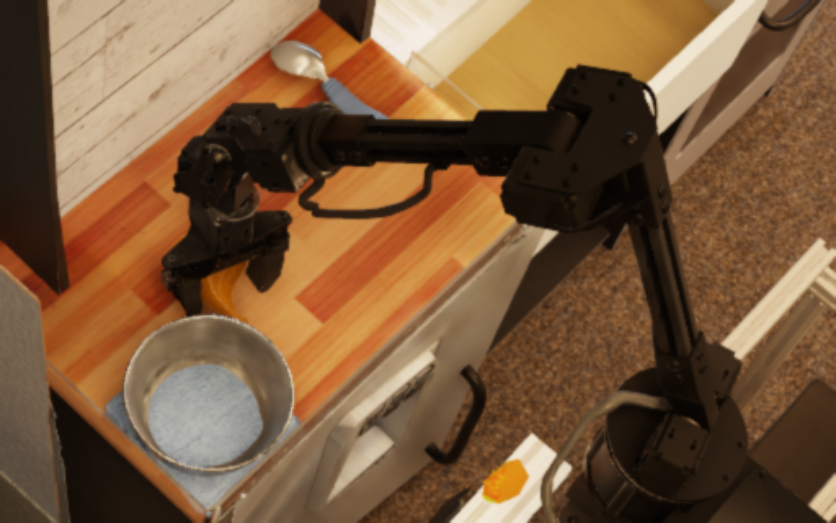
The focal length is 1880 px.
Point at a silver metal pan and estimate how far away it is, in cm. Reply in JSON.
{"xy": [206, 335], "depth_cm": 133.2}
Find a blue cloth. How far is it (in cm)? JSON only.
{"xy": [186, 424], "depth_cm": 132.4}
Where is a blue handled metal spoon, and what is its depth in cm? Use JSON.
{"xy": [311, 67], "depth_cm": 147.8}
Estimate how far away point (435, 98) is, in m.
1.50
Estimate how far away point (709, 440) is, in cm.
128.3
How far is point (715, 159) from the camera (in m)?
2.17
